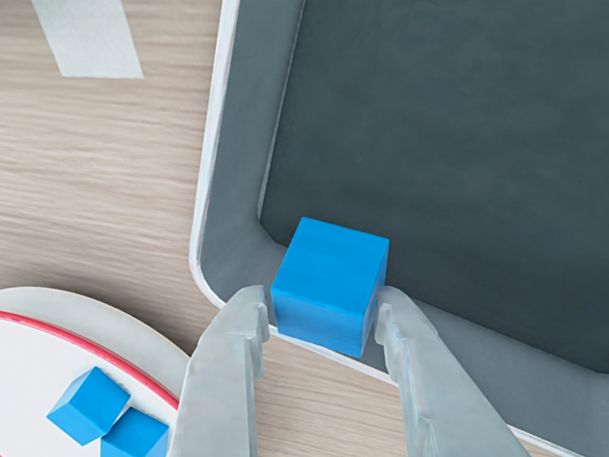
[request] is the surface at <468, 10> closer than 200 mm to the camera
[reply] Yes
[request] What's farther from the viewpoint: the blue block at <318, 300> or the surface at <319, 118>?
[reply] The surface at <319, 118>
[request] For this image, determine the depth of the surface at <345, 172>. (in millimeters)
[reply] 166 mm
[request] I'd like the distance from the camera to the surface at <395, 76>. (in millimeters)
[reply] 145 mm
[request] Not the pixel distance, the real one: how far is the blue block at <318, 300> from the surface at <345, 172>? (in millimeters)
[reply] 47 mm
